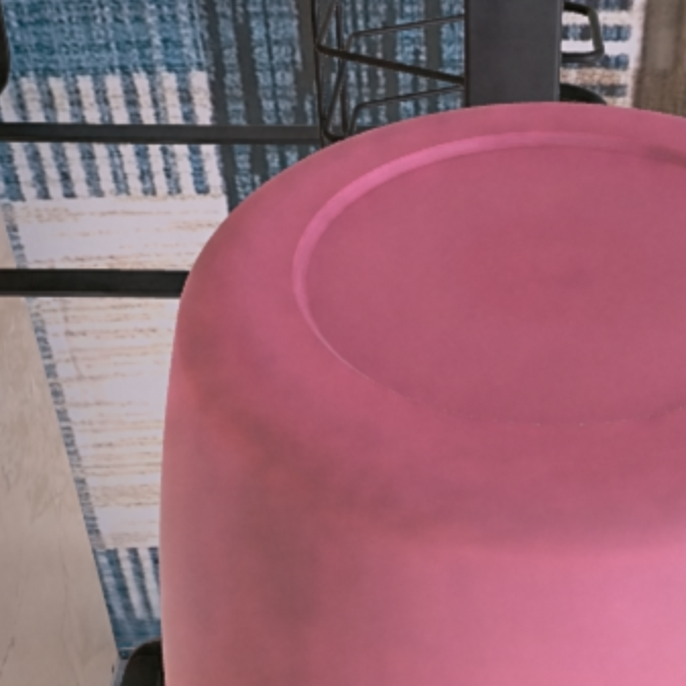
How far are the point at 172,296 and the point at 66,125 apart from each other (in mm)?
119

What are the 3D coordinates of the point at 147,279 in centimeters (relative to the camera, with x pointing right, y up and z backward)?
(-4.8, 1.6, -34.3)

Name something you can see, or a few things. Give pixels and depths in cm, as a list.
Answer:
- opaque pink cup (581,361): 9.4 cm

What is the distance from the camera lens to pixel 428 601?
8.5 centimetres

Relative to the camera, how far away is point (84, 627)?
0.800 meters

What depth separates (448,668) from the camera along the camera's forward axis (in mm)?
86

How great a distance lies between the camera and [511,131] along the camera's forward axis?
0.389 feet

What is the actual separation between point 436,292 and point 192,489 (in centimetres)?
2.3

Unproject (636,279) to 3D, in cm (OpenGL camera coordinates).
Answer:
(2.2, 0.5, -10.1)

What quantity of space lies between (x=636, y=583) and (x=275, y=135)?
1.144 ft

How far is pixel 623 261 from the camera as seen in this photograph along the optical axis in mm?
103

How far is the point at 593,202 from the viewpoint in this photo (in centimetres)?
11.0

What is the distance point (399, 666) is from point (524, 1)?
0.575 feet

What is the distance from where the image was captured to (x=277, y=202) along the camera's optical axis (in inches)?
4.40

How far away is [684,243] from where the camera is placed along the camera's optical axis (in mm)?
105
